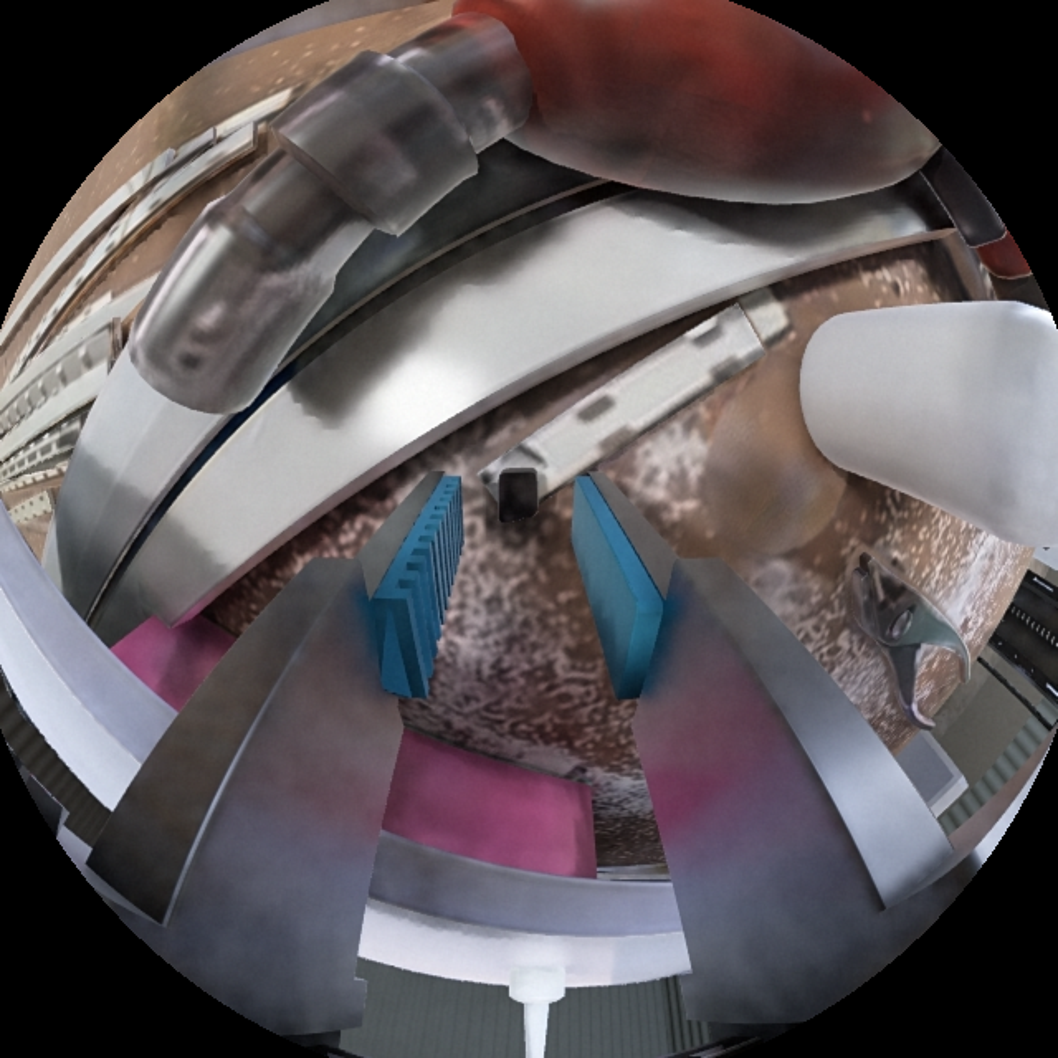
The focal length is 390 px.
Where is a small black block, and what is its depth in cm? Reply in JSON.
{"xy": [509, 481], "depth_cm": 9.3}
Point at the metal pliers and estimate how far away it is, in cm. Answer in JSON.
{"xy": [910, 627], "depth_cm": 10.5}
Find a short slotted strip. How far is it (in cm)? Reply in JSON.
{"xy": [698, 366], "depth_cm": 8.7}
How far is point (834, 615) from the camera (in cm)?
11.4
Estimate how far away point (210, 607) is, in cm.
12.5
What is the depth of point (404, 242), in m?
0.073
